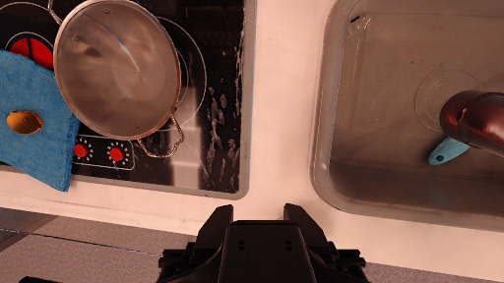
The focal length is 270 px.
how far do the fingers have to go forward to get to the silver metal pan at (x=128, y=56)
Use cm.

About 6.7 cm.

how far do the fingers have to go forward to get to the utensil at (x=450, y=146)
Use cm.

About 7.8 cm.

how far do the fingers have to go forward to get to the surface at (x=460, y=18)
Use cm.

About 8.5 cm.

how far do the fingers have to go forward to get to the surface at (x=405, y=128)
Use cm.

About 9.4 cm.

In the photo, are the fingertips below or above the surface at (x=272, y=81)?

Below.

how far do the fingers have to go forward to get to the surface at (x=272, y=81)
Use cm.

About 5.4 cm.

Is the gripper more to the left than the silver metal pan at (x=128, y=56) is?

No.

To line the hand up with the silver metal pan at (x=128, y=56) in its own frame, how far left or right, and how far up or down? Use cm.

Left 10.5 cm, up 10.6 cm.

